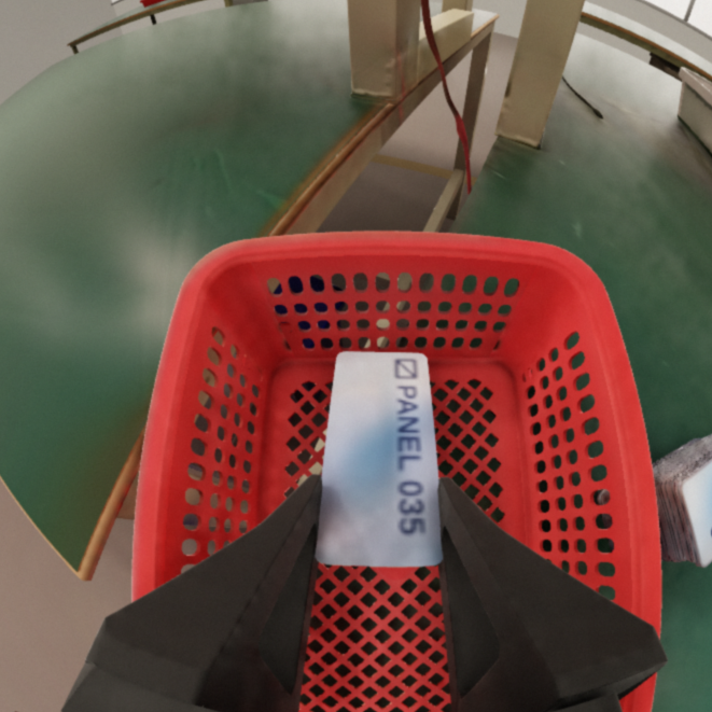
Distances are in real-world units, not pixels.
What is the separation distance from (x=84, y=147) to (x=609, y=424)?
585 mm

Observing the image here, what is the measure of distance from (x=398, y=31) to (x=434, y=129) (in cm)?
155.3

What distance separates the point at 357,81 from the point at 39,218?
14.33 inches

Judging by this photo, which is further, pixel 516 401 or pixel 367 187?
pixel 367 187

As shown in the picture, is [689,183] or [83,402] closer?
[83,402]

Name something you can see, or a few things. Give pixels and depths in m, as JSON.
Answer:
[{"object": "small red basket", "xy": [540, 308], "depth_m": 0.134}, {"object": "white-blue panel", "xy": [386, 474], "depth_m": 0.108}]

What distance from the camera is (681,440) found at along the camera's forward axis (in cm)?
14.1

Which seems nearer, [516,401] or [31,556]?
[516,401]

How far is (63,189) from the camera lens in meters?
0.29

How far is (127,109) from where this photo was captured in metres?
0.37

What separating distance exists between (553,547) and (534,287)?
103mm

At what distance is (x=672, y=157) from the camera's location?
0.879ft

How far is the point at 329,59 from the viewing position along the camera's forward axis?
373mm

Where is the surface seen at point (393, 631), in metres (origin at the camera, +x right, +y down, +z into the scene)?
(0.013, 0.111, 0.117)

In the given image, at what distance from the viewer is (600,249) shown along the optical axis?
20.1cm

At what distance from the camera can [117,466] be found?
159 mm

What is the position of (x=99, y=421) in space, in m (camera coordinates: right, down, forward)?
(-0.146, 0.037, 0.171)

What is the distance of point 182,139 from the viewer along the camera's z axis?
0.30m
